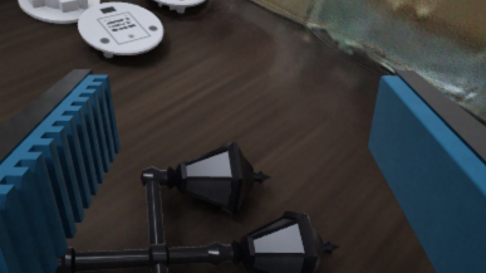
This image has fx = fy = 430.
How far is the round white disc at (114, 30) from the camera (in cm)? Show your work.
Actual size ≈ 3.8 cm
Edge pixels: (79, 30), (162, 30)
Size in the image = 162 − 79 = 83 px
Depth = focal length × actual size / size in the image = 430 × 3.8 / 83 = 19.7 cm
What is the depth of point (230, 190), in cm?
14.4
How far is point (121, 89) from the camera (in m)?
0.19
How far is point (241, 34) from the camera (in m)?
0.23
